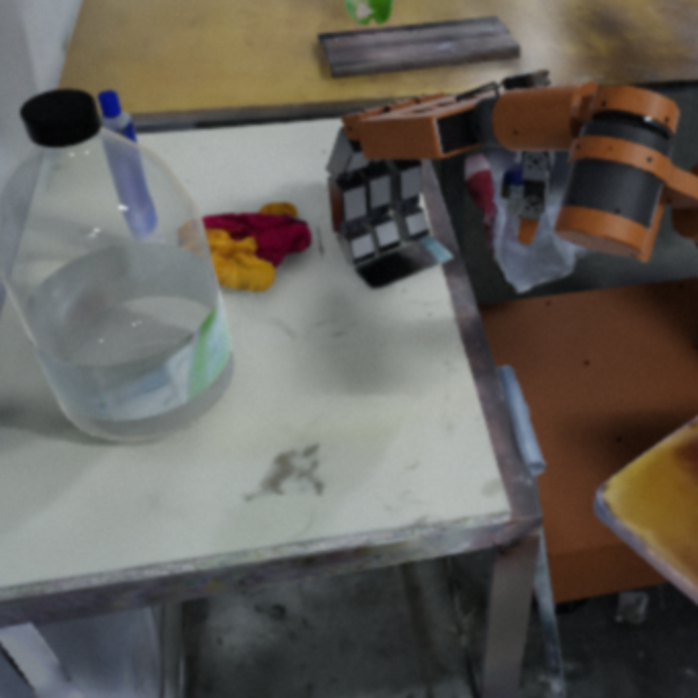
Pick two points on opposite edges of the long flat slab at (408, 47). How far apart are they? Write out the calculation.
Real span ≈ 28.6 cm
Opposite edges: (323, 56), (513, 37)
Span in pixels = √((513 - 323)² + (56 - 37)²) = 191 px
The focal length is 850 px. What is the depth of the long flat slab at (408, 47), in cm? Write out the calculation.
Depth = focal length × real span / span in pixels = 850 × 28.6 / 191 = 127.3 cm
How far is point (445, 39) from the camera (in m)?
1.268
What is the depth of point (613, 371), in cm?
158.1
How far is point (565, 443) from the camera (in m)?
1.455
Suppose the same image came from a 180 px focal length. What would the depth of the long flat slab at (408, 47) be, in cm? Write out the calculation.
Depth = focal length × real span / span in pixels = 180 × 28.6 / 191 = 27.0 cm
